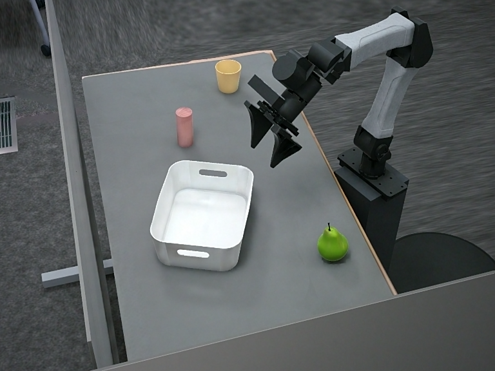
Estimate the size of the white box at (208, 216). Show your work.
Physical size ≈ 22.9 cm
Opposite edges: (155, 209), (246, 221)
Apparent size = √((246 − 155)² + (221 − 209)²) = 92 px
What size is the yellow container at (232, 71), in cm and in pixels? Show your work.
Physical size ≈ 10.1 cm
Opposite edges: (228, 60), (228, 93)
Apparent size = 93 − 60 = 33 px
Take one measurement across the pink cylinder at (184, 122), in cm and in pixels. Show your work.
Physical size ≈ 11.2 cm
Opposite edges: (183, 107), (186, 147)
Apparent size = √((186 − 183)² + (147 − 107)²) = 40 px
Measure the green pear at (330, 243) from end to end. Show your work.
Physical size ≈ 6.8 cm
Opposite edges: (320, 255), (341, 233)
Apparent size = √((341 − 320)² + (255 − 233)²) = 30 px
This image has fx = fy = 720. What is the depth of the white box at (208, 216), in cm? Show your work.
Distance = focal length × physical size / apparent size = 720 × 22.9 / 92 = 179.2 cm
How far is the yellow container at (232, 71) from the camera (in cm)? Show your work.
Distance = focal length × physical size / apparent size = 720 × 10.1 / 33 = 220.4 cm
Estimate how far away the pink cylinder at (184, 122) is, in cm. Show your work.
Distance = focal length × physical size / apparent size = 720 × 11.2 / 40 = 201.6 cm
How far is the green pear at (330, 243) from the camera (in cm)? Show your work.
Distance = focal length × physical size / apparent size = 720 × 6.8 / 30 = 163.2 cm
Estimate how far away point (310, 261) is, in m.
1.666
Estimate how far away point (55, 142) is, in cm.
320.2
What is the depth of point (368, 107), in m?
3.429
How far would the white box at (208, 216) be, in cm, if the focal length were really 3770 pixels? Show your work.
Distance = focal length × physical size / apparent size = 3770 × 22.9 / 92 = 938.4 cm
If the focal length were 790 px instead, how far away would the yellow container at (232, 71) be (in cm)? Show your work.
Distance = focal length × physical size / apparent size = 790 × 10.1 / 33 = 241.8 cm
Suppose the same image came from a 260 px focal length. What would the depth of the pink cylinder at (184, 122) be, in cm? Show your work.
Distance = focal length × physical size / apparent size = 260 × 11.2 / 40 = 72.8 cm
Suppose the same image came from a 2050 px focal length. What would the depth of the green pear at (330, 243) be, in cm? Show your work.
Distance = focal length × physical size / apparent size = 2050 × 6.8 / 30 = 464.7 cm
